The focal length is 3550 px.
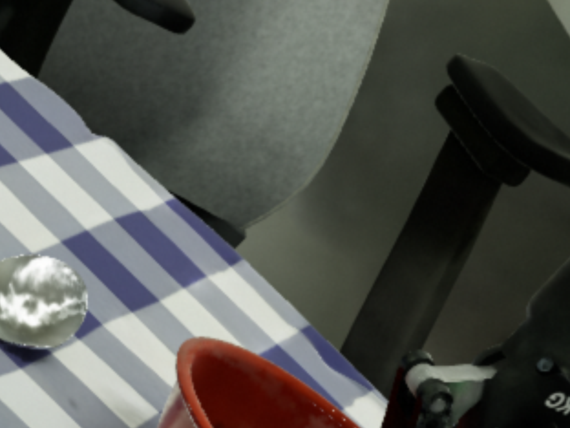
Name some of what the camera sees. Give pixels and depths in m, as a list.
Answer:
- spoon [33,288]: 1.392 m

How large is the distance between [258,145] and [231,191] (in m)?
0.05

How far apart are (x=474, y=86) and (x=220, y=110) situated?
8.32 inches

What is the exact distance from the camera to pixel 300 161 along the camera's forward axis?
9.737 feet

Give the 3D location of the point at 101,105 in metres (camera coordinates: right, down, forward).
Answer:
(-0.146, -0.086, 2.817)

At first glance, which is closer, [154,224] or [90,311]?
[90,311]

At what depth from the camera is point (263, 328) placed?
1623 millimetres

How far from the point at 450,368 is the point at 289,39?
1665mm

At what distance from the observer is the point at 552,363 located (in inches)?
49.67

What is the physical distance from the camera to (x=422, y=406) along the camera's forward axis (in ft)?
4.10

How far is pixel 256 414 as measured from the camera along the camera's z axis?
1.38 m

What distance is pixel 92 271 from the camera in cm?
150.7

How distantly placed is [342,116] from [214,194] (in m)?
0.13

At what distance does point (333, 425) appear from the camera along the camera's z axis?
4.567 ft

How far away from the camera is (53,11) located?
2505 mm

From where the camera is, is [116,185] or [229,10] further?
[229,10]

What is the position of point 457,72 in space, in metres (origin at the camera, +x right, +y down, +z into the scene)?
(0.143, -0.117, 2.940)

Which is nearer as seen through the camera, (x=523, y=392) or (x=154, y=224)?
(x=523, y=392)
